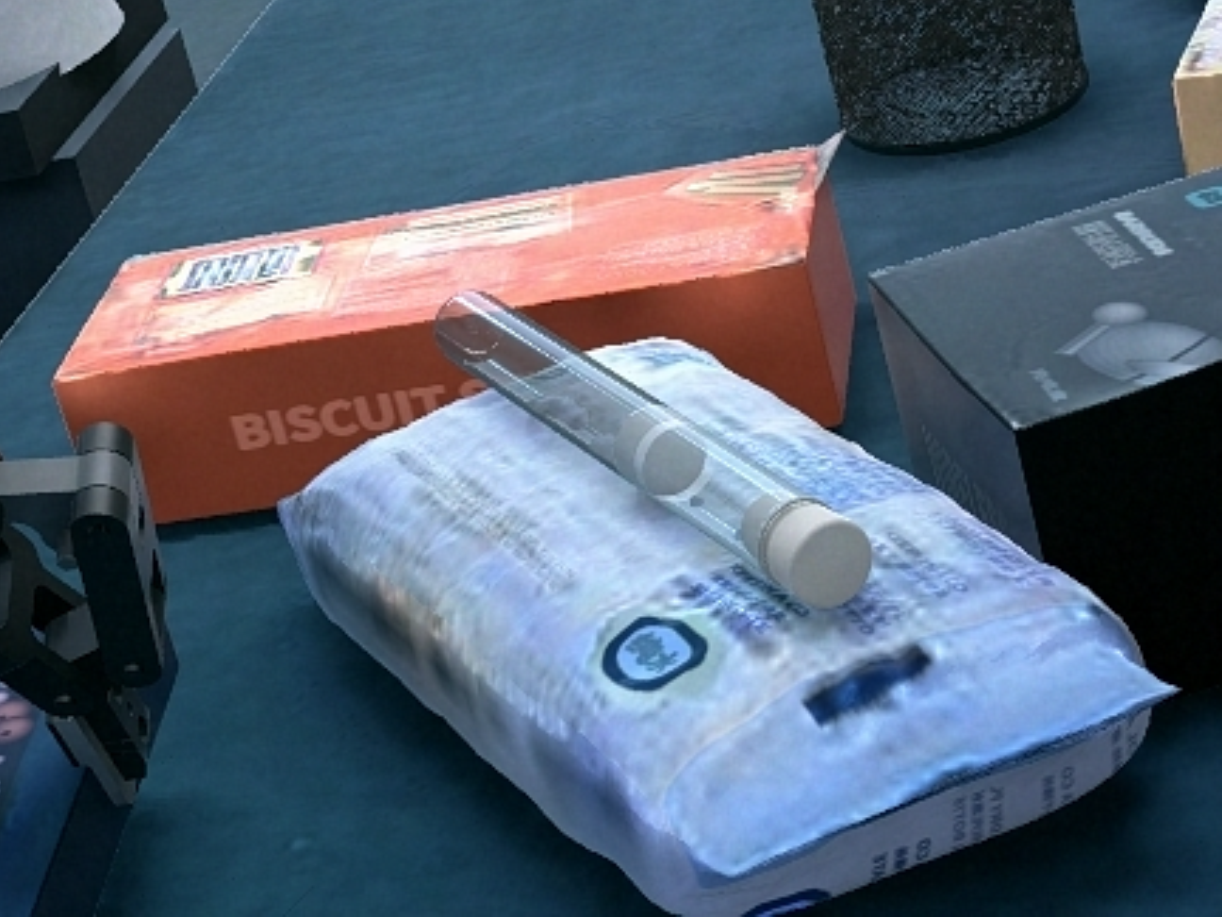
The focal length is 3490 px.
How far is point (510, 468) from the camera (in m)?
0.845
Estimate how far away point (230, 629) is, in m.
0.940
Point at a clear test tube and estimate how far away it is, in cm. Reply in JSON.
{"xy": [603, 411], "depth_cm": 81.9}
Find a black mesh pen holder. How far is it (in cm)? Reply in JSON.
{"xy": [1002, 86], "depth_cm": 115.4}
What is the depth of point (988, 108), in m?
1.138
